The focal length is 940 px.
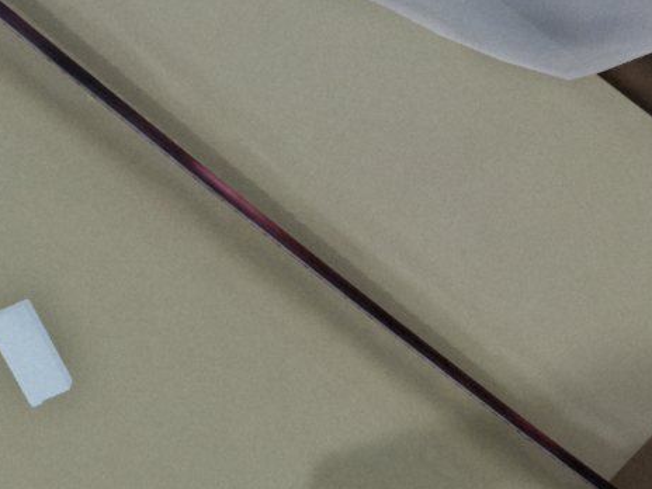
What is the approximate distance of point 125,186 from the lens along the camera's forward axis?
0.396 ft

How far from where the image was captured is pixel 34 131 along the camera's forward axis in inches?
4.61

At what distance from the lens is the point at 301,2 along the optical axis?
4.61 inches

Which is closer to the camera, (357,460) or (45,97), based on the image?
(45,97)

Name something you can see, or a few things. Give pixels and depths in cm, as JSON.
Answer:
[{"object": "thin wire", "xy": [399, 329], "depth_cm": 12.8}]

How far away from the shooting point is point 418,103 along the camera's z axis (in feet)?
0.40

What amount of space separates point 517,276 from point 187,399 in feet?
0.16

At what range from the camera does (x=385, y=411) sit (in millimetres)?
135

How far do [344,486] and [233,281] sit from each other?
0.117 ft

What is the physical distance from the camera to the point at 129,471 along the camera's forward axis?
133 mm

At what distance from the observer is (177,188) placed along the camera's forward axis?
12.2 cm

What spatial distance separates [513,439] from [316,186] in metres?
0.05

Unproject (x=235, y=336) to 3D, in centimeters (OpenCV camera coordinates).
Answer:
(-1.3, 1.3, 12.9)

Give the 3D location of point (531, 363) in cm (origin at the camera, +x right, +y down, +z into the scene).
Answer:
(2.8, 1.7, 13.6)

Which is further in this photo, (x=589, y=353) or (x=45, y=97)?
(x=589, y=353)

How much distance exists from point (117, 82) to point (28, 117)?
12 mm

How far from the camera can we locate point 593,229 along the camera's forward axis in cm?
13.1
